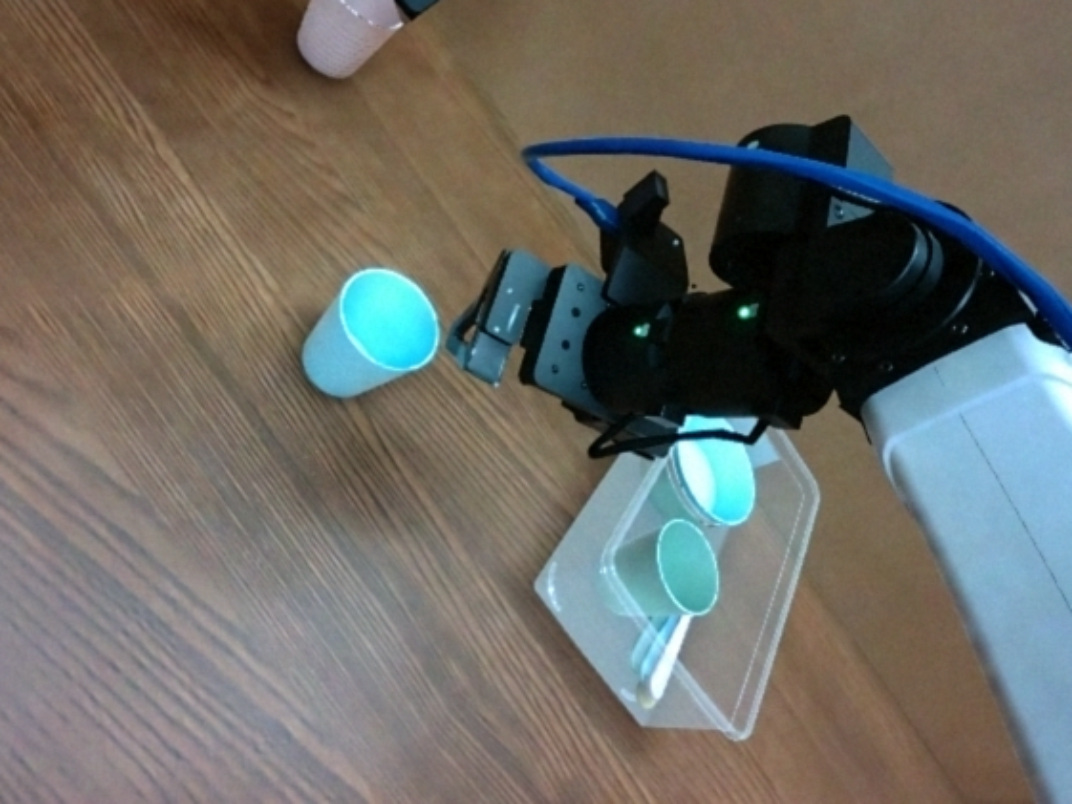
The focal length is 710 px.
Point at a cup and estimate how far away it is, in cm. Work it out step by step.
Pixel: (373, 329)
Edges: (319, 389), (418, 290)
Apparent span = √((418 − 319)² + (389 − 290)²) = 140 px
True span ≈ 10.1 cm
Depth = focal length × true span ÷ apparent span = 710 × 10.1 ÷ 140 = 51.2 cm
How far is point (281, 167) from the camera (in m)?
0.579
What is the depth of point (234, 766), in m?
0.394
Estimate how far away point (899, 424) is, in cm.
20.2
